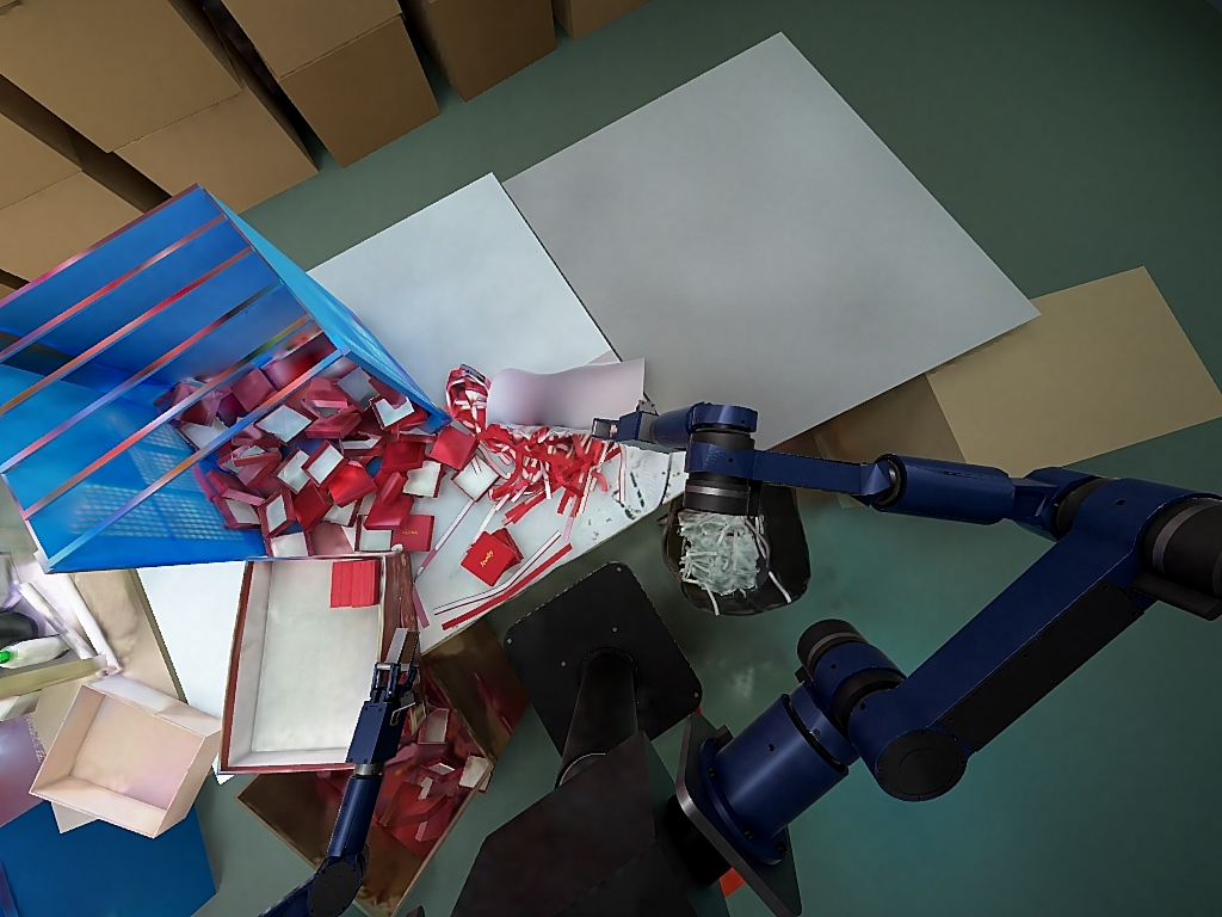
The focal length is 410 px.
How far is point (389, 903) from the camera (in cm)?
108.5
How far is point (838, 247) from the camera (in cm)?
115.5
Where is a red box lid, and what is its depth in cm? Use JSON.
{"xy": [483, 562], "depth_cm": 92.6}
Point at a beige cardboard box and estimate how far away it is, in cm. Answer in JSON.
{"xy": [154, 763], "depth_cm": 93.9}
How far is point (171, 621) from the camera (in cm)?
100.1
